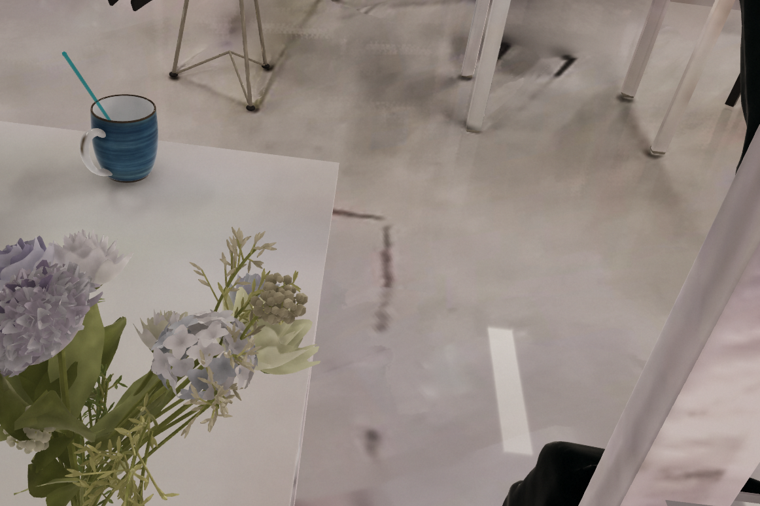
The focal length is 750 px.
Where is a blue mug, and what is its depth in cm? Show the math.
Position in the image: (131, 148)
Opposite edges: (113, 180), (127, 94)
Apparent span = sqrt((127 - 113)^2 + (180 - 94)^2) = 87 px
Physical span ≈ 11.3 cm
Depth = focal length * physical span / apparent span = 750 * 11.3 / 87 = 97.4 cm
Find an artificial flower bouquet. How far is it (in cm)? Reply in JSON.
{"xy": [63, 332], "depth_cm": 33.6}
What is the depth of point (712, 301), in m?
0.262
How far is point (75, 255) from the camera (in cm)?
39.5
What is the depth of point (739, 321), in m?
0.257
